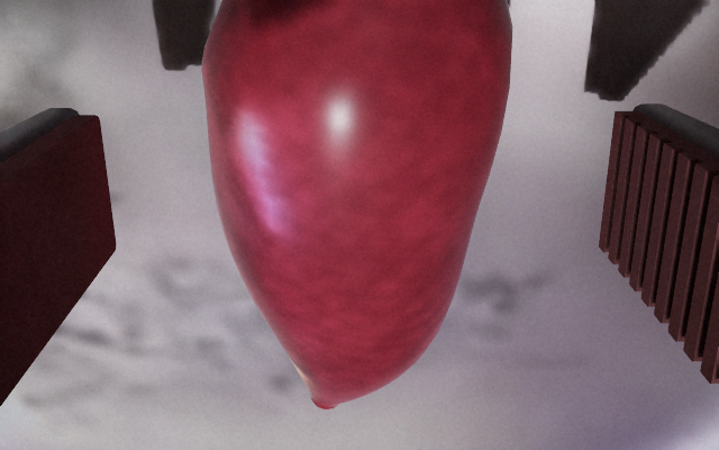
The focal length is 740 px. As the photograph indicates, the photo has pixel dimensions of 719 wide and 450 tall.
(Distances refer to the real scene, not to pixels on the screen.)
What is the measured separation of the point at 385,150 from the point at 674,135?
1.33 inches

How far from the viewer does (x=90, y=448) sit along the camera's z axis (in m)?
0.190

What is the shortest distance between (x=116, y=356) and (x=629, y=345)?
11.5cm

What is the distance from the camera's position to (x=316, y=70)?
0.288 ft

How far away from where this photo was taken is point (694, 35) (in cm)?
12.3

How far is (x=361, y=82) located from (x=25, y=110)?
85 millimetres

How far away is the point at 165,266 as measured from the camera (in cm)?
15.9

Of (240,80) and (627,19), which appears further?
(627,19)

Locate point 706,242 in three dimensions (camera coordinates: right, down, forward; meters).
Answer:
(0.034, 0.002, 0.073)

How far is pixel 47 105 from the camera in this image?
142 mm

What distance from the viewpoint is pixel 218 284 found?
161mm

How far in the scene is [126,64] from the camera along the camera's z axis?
0.137 m

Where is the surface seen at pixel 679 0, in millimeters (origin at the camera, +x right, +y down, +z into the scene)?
(52, -36, 120)

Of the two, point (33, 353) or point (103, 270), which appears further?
point (103, 270)

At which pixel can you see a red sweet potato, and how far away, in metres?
(331,253), 0.102 metres

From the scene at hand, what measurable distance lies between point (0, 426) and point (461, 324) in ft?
0.395

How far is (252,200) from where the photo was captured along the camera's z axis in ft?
0.333

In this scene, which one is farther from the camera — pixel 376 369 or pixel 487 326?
pixel 487 326
